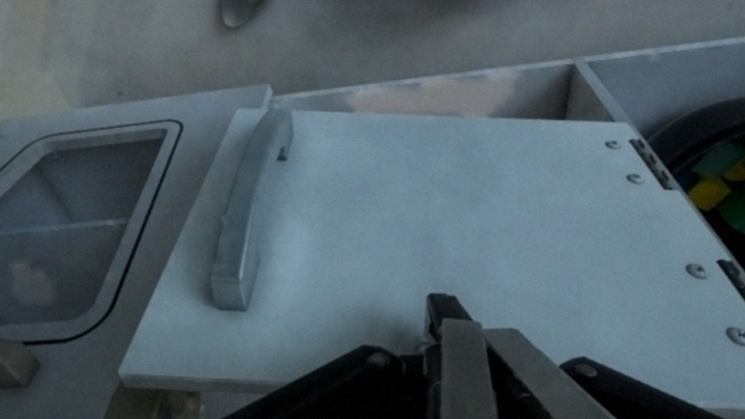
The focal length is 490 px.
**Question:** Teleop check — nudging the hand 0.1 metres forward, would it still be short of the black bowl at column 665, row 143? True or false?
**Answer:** true

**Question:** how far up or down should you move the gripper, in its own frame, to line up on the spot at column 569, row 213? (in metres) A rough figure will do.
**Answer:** 0.02 up

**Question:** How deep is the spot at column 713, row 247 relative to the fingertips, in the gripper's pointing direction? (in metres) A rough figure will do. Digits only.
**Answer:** 0.05

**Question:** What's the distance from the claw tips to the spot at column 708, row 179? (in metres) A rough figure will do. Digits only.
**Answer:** 0.37

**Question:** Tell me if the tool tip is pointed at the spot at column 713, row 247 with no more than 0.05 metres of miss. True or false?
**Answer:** false

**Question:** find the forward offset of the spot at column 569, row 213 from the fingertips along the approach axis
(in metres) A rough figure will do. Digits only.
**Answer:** 0.07

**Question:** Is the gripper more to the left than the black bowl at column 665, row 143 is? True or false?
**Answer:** true

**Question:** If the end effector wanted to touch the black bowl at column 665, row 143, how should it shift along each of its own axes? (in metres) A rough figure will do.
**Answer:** 0.20 to the right, 0.04 up, 0.22 forward

